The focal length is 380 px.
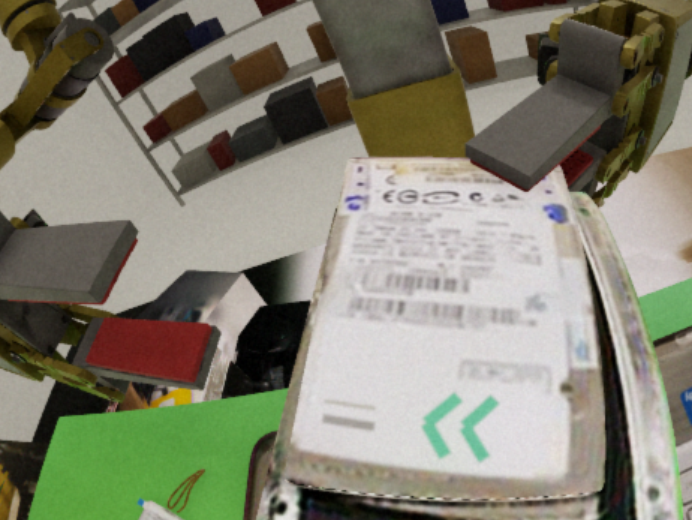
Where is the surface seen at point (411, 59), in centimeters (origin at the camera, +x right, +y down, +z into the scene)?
(7.5, -23.0, 38.8)

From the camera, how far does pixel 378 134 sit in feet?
1.475

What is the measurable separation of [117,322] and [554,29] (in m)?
0.201

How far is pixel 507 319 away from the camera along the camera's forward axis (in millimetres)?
74

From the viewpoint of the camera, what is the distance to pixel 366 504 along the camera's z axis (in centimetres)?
6.1

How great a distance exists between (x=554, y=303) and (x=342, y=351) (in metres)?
0.048

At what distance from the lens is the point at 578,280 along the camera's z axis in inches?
2.99

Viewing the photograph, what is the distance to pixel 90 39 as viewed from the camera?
31.3 cm

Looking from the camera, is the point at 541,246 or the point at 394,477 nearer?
the point at 394,477

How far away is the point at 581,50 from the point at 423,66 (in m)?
0.327

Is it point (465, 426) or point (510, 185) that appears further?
point (510, 185)

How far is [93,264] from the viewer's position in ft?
0.253

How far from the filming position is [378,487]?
0.058m

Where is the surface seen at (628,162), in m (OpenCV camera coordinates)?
(0.144, -0.052, 0.152)

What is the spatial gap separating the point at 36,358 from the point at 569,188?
0.748 feet

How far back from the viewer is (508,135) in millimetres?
102

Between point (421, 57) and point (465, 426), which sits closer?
point (465, 426)
